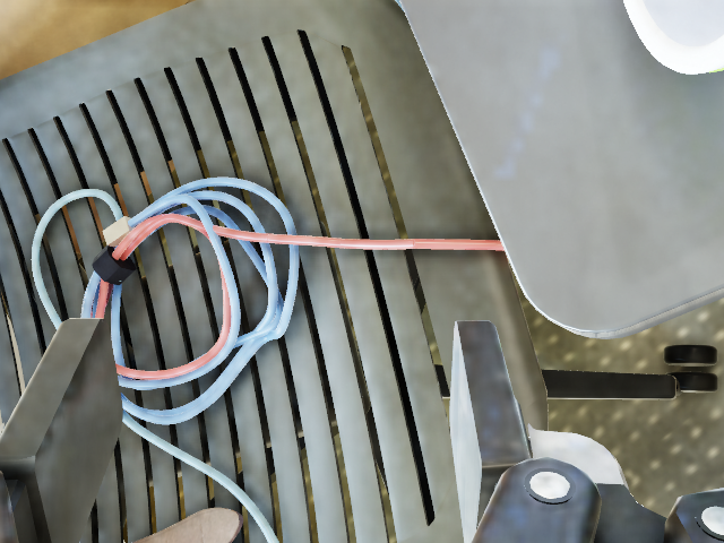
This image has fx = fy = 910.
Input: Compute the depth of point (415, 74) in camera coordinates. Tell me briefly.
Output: From the lens, point (415, 74) is about 54.9 cm away.
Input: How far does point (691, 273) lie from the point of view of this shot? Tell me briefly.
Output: Point (691, 273) sits 21.1 cm from the camera.
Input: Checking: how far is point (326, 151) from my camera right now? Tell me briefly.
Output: From where the picture was taken, point (326, 151) is about 56.4 cm away.
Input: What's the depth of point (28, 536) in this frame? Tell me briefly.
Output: The camera is separated from point (28, 536) by 11.7 cm.
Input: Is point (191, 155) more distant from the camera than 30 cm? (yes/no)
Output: yes
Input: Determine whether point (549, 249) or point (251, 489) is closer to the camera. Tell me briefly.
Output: Between point (549, 249) and point (251, 489), the one more in the foreground is point (549, 249).
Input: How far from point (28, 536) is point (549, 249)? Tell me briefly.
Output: Point (549, 249) and point (28, 536) sit about 14.6 cm from each other.
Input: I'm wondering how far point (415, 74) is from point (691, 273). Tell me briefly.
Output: Going straight from point (691, 273) to point (415, 74) covers 36.2 cm.
